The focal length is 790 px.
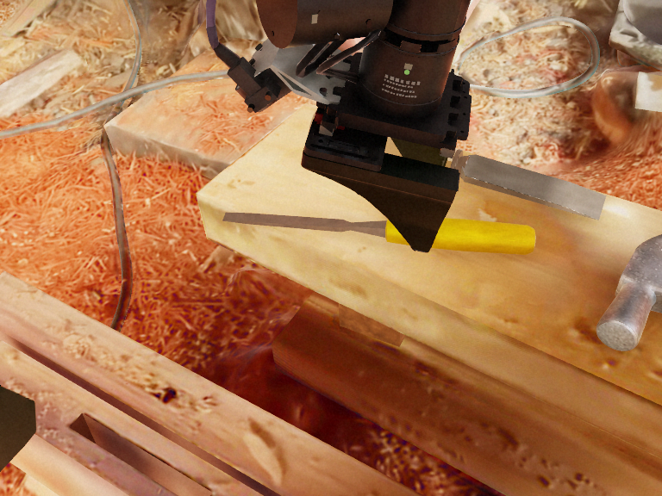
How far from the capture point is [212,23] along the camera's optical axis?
506 millimetres

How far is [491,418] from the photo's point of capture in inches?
26.61

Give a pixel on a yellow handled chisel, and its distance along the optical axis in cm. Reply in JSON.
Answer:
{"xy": [500, 237], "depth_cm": 59.3}

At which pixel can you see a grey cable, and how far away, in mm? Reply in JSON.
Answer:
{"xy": [576, 22], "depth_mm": 1247}

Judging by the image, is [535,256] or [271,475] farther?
[535,256]

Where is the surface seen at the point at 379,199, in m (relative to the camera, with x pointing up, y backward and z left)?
(0.032, -0.523, -0.032)

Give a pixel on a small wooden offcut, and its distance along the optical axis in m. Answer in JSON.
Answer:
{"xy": [58, 70], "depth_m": 1.282}

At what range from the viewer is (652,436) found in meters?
0.530

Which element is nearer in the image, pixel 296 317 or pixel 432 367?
pixel 432 367

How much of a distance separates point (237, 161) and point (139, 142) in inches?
15.65

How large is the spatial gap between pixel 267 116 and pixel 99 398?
1.895 ft

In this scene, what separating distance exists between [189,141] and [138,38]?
34.7cm

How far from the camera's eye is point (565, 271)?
1.937 feet

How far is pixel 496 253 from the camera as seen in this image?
0.606 meters

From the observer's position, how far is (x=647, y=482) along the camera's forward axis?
0.628 meters

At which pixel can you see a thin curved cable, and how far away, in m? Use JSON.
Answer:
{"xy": [125, 249], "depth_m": 0.975}

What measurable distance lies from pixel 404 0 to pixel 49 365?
368 millimetres

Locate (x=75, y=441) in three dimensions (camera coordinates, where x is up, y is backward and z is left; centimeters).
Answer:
(-13.0, -53.2, 17.2)

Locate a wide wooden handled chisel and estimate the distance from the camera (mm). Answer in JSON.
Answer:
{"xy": [590, 202], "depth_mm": 631}

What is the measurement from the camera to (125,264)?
3.132ft

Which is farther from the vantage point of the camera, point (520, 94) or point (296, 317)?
point (520, 94)

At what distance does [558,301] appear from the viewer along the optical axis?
0.570m
